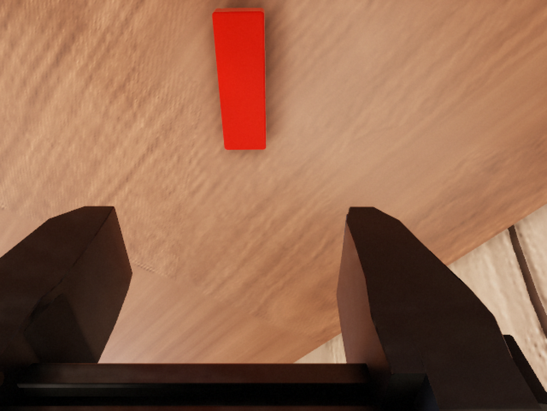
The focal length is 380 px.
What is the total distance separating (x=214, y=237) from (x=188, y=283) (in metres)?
0.037

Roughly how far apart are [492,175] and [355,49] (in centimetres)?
8.6

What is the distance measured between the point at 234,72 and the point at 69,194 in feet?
0.319

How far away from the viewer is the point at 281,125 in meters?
0.152

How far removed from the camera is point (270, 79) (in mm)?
142

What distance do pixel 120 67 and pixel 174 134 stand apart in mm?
31

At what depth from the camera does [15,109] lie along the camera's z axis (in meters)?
0.147

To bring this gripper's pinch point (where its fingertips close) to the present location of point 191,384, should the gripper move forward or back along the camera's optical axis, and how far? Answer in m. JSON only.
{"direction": "back", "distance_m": 0.036}

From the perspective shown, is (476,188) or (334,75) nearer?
(334,75)

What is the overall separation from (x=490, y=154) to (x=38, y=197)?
0.200 metres

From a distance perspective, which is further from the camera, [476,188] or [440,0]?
[476,188]

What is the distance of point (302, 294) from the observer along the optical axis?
8.35 inches

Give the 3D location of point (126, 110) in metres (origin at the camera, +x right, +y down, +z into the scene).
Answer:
(-0.058, -0.037, 0.148)

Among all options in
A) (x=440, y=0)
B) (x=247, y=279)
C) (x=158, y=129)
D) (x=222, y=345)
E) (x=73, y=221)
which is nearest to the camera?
(x=73, y=221)

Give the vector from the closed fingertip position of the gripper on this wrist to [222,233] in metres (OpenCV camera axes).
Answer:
(-0.015, 0.006, 0.092)

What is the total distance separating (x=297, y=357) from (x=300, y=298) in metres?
0.058

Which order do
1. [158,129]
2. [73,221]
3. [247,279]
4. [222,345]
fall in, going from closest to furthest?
[73,221] < [158,129] < [247,279] < [222,345]

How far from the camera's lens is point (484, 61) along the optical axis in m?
0.139

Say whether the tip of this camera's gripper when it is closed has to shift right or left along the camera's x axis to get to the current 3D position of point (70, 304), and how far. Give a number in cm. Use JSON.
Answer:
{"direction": "left", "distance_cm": 2.6}

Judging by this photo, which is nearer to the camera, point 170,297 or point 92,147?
point 92,147

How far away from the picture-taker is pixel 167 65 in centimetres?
13.8

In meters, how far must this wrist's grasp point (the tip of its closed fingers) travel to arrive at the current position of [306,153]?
0.077

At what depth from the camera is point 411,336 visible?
0.172ft

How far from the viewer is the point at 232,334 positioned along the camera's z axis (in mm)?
232

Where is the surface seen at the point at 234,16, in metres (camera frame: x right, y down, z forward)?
(-0.012, -0.060, 0.120)

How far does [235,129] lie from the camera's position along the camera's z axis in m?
0.143

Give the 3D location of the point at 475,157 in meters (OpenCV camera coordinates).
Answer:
(0.087, -0.020, 0.162)
